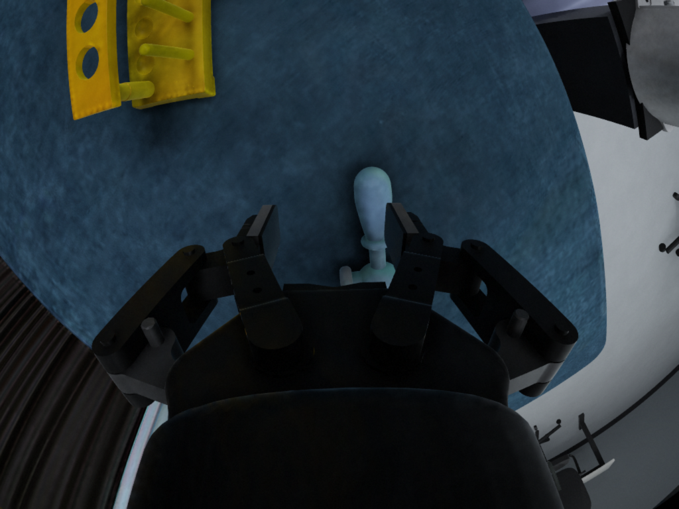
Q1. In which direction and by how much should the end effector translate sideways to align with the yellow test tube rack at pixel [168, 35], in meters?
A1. 0.127 m left.

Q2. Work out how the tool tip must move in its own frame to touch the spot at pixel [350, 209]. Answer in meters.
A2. 0.017 m right, 0.039 m down, 0.114 m forward.

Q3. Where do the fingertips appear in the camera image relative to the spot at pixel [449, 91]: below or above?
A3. Below.

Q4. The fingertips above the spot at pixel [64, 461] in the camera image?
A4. Yes.

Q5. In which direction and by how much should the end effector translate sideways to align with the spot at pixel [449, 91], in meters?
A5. 0.099 m right.

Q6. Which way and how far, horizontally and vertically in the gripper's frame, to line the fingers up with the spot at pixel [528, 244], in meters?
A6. 0.220 m right, 0.078 m down.

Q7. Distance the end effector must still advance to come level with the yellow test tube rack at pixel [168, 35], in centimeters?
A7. 9.7 cm.

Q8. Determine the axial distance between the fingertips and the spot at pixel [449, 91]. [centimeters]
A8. 11.4 cm.

